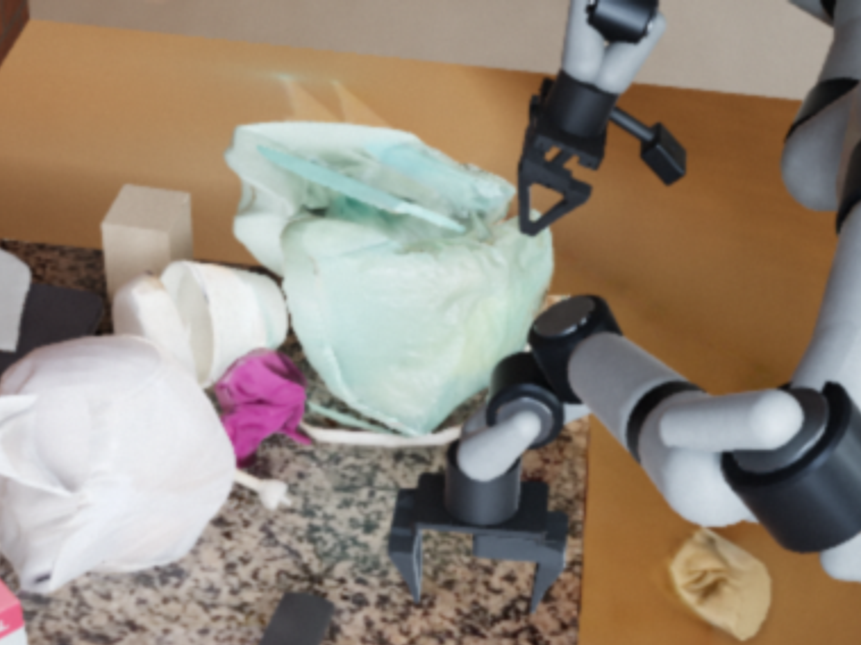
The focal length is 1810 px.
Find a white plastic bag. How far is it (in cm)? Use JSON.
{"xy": [85, 437], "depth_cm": 149.2}
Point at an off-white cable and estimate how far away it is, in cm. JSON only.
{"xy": [337, 434], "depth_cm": 175.3}
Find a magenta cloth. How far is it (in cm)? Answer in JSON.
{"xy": [276, 396], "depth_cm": 173.3}
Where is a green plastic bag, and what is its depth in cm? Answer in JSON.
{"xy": [398, 328], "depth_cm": 168.6}
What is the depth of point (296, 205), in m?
1.770
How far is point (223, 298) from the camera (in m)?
1.738
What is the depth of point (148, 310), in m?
1.688
